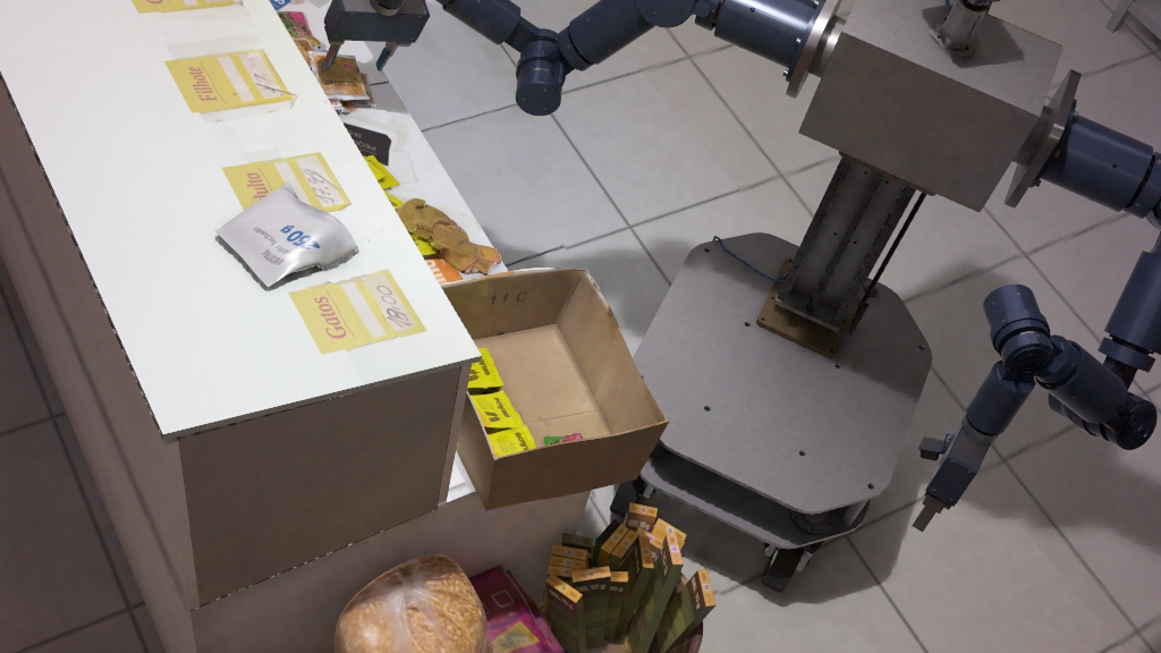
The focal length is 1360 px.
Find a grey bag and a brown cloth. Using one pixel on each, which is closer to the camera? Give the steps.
Grey bag: at (294, 243), depth ~ 170.1 cm
Brown cloth: at (476, 255), depth ~ 232.4 cm
Depths: 170.1 < 232.4
Closer to the camera: grey bag
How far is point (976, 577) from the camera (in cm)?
292.4
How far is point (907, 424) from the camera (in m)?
2.633
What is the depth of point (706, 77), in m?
3.693
